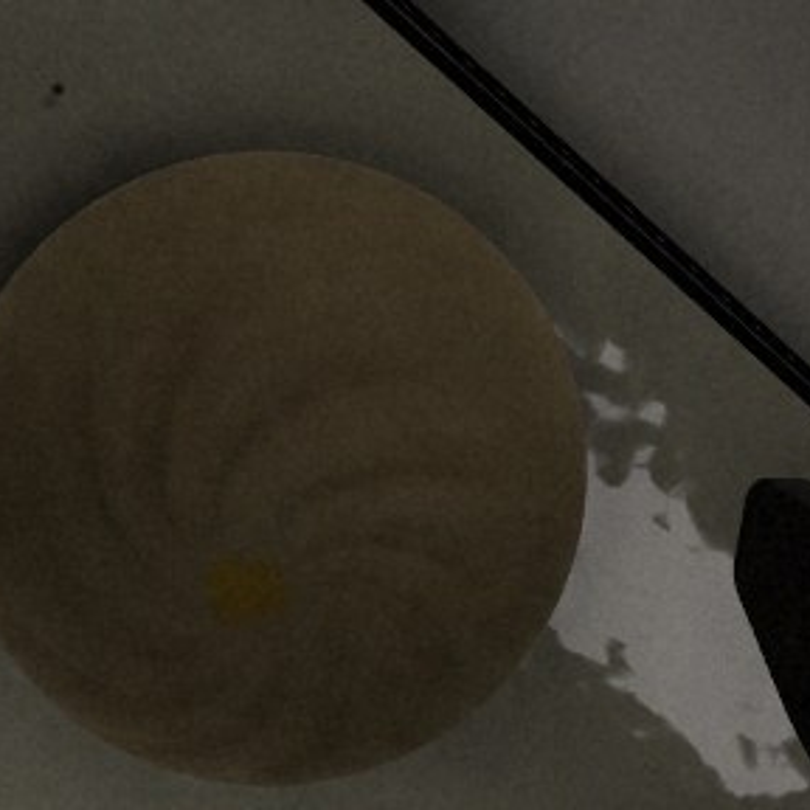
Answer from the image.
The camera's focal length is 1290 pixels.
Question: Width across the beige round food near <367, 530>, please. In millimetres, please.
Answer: That'd be about 56mm.

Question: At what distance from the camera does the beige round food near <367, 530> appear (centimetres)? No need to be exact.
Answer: Approximately 10cm.

